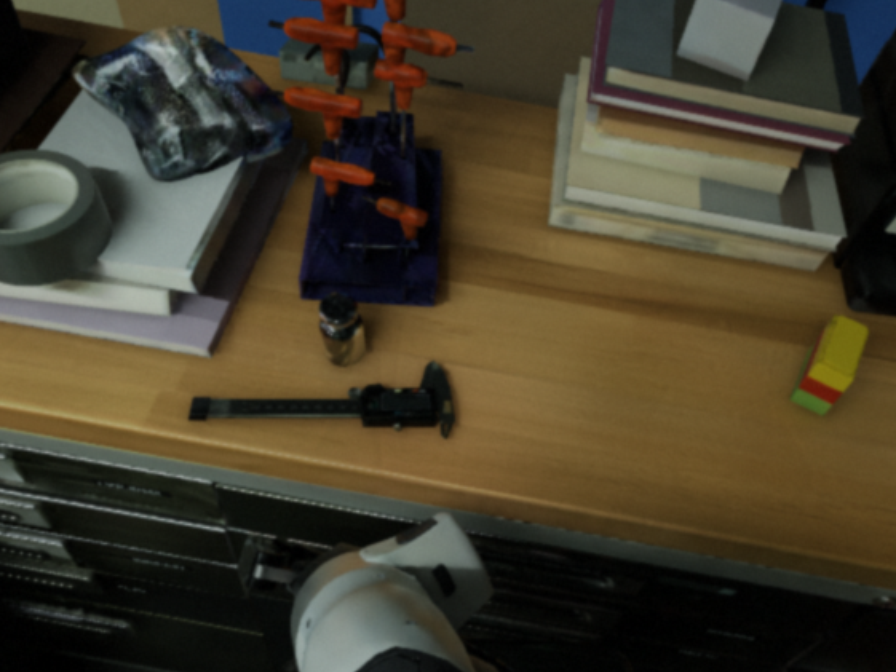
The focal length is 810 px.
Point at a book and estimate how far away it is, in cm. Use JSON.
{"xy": [797, 59], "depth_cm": 76.7}
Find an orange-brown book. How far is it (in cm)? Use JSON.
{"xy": [670, 134], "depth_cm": 77.1}
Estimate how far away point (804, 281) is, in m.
0.82
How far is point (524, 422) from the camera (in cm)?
68.2
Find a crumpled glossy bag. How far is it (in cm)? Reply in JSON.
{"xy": [206, 83], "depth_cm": 70.3}
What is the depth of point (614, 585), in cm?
73.2
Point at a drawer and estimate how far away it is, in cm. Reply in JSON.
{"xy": [168, 527], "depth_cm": 77.7}
